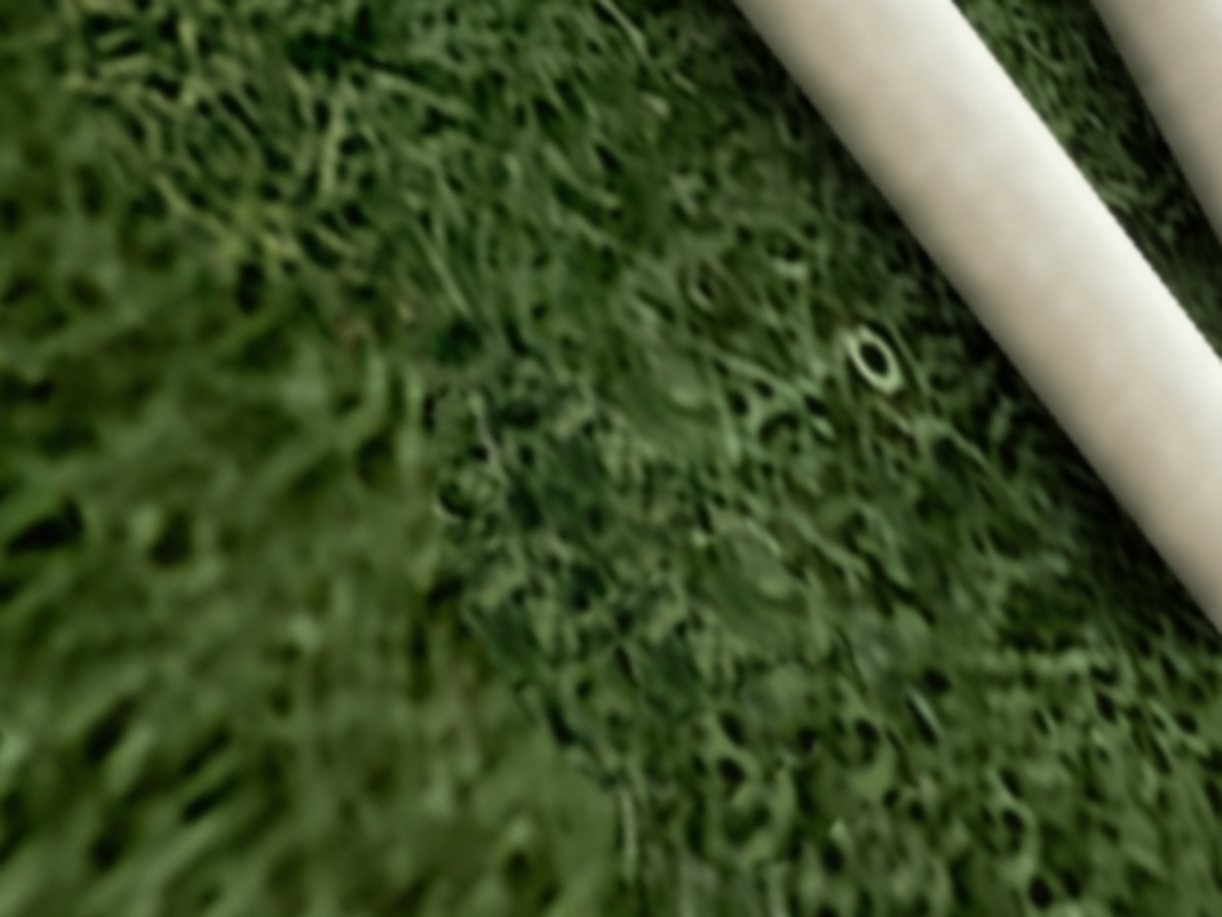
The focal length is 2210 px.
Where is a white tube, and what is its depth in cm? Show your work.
Pixel: (938, 92)
Endpoints: (875, 186), (1010, 82)
Size in the image = √((1010 - 875)² + (186 - 82)²) = 170 px
Real size ≈ 2.9 cm
Depth = focal length · real size / size in the image = 2210 · 2.9 / 170 = 37.7 cm
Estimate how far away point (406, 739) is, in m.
0.275
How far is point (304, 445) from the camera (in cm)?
28.3
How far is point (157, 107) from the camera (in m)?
0.289
